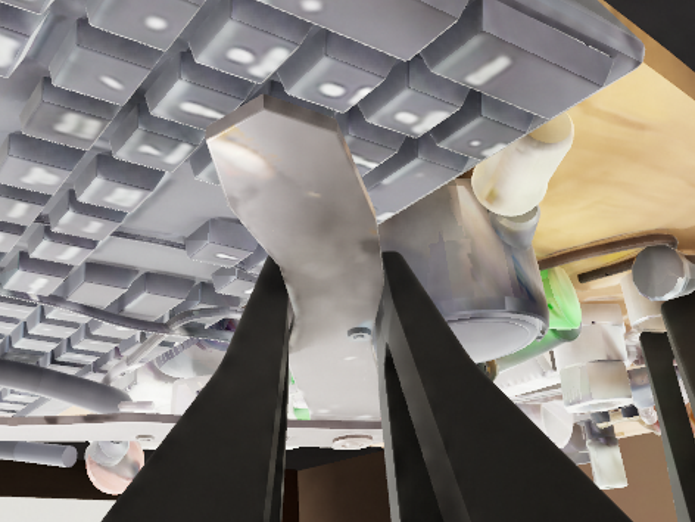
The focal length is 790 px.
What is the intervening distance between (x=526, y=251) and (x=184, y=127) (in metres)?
0.115

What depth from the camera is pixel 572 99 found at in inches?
6.10

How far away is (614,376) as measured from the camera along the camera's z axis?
0.344 metres

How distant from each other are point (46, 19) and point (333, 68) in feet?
0.165

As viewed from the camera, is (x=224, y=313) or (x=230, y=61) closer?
(x=230, y=61)

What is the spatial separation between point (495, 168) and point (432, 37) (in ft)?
0.253

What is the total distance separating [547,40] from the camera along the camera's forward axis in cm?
14.3

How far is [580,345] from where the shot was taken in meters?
0.348

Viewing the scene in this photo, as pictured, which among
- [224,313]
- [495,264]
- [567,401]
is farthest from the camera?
[567,401]

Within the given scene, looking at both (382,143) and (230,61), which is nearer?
(230,61)

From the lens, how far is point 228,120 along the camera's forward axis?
0.078 metres

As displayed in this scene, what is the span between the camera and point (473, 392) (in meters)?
0.096

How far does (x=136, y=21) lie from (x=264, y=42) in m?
0.022

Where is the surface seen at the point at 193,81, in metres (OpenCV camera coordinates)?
(-0.028, -0.033, 0.140)

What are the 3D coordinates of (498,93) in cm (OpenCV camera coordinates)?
(2.9, -3.2, 15.1)

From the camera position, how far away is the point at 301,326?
126 millimetres

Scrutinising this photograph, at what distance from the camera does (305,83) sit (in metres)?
0.143
